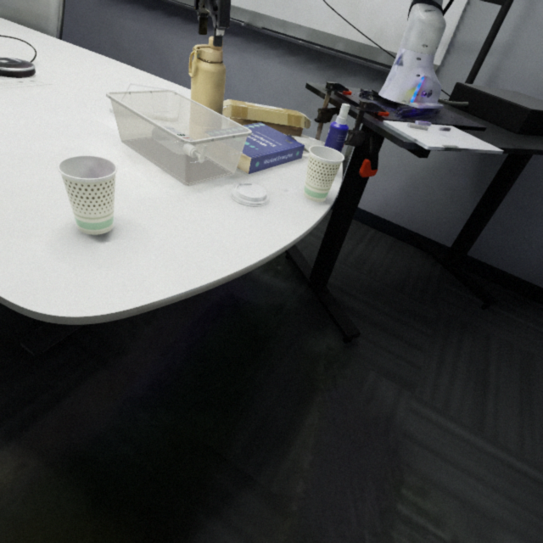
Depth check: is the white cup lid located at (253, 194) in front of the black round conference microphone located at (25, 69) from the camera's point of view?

yes

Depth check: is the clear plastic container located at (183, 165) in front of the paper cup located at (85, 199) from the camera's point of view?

no

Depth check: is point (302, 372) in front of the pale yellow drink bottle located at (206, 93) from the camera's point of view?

no

